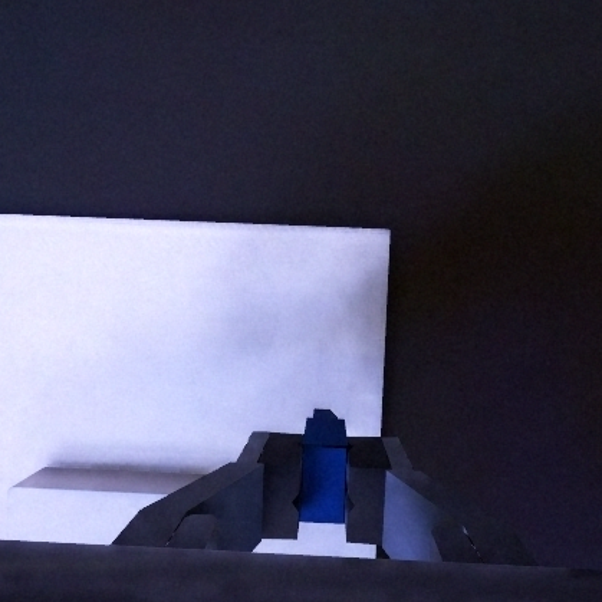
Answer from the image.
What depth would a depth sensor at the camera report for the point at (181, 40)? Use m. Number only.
0.139
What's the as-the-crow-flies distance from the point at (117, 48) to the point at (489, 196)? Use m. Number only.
0.181
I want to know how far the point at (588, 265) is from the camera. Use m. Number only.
0.123
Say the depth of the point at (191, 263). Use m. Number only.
0.135
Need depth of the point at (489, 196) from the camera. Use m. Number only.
0.127
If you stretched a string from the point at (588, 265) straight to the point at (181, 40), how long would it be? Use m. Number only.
0.210
